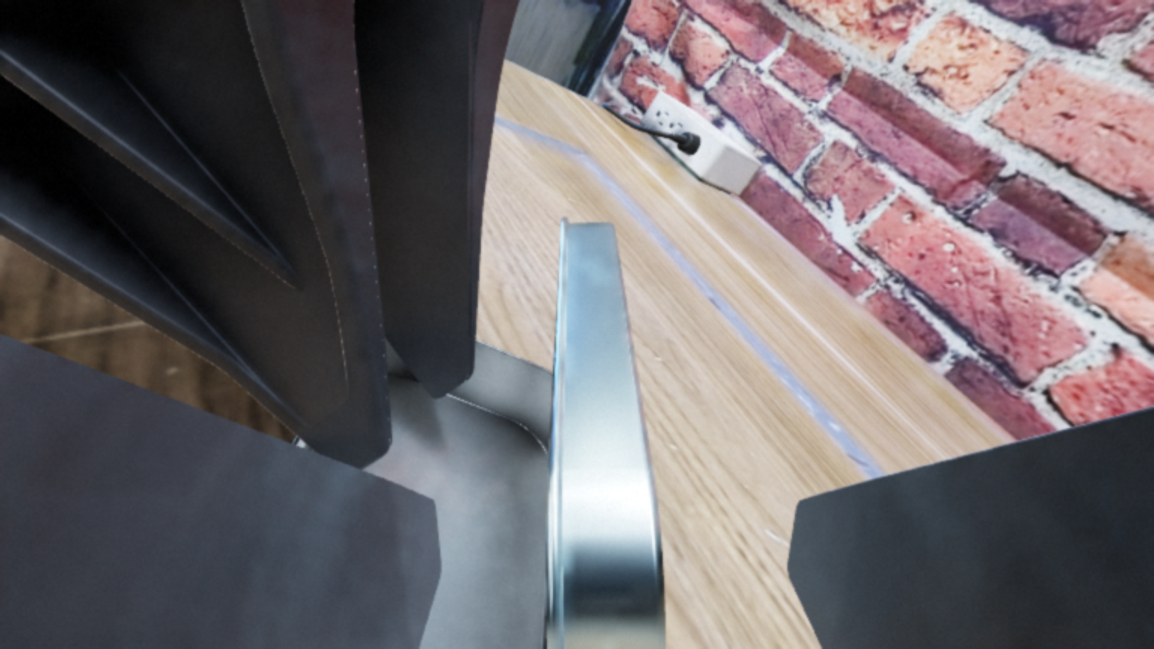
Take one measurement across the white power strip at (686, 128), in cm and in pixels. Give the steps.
Real size ≈ 6.0 cm
Endpoints: (668, 153), (698, 113)
Size in pixels = √((698 - 668)² + (153 - 113)²) = 50 px
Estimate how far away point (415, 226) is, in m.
0.117
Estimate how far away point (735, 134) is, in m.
0.673
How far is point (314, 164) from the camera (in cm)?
7.2
